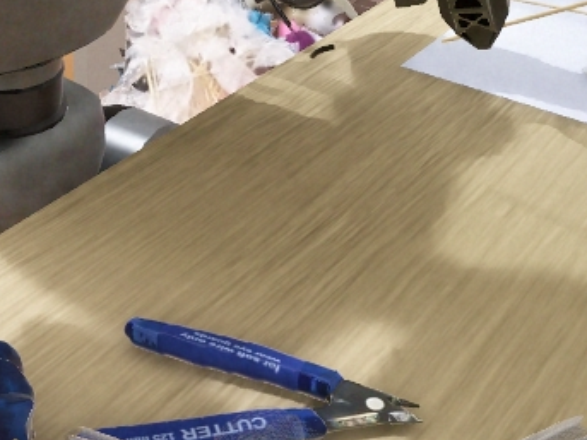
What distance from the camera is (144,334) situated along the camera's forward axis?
49.5 centimetres

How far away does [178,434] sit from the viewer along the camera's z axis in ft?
1.45

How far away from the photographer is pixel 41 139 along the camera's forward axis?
27.15 inches

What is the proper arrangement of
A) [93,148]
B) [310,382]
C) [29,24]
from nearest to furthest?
1. [310,382]
2. [29,24]
3. [93,148]

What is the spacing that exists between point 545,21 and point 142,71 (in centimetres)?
121.4

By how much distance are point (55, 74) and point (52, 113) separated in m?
0.03

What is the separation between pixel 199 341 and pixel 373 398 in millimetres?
78

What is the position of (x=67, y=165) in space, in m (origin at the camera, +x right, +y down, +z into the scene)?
(-0.144, -0.035, 0.712)

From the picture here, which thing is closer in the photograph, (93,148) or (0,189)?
(0,189)

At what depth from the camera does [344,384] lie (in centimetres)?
48.2

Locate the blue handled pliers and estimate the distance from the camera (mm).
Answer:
(237, 353), 487 mm

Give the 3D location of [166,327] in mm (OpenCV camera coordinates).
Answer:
(-56, 47, 497)

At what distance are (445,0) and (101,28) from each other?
26.4 centimetres

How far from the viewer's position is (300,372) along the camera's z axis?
1.577 feet

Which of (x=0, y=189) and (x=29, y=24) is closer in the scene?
(x=29, y=24)

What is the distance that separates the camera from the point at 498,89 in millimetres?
756

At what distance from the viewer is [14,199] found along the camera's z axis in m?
0.68

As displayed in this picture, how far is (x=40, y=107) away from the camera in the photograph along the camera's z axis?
0.69m
